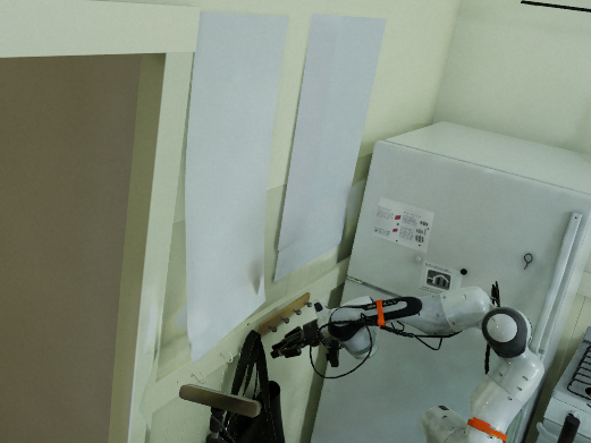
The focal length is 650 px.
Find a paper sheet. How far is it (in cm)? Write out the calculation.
Location: (343, 154)
Edges: (305, 263), (369, 17)
Span in pixels = √((369 − 305)² + (263 − 17)²) = 254 px
Physical span ≈ 83.1 cm
Distance from the camera = focal length × physical span ÷ span in pixels = 650 × 83.1 ÷ 254 = 212.7 cm
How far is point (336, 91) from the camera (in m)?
2.023
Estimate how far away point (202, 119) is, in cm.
147.7
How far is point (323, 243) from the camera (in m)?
2.305
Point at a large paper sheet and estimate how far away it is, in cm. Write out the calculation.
Location: (219, 111)
Edges: (215, 345), (243, 13)
Span in pixels = √((243 − 215)² + (345 − 13)²) = 333 px
Physical span ≈ 82.2 cm
Distance from the camera = focal length × physical span ÷ span in pixels = 650 × 82.2 ÷ 333 = 160.5 cm
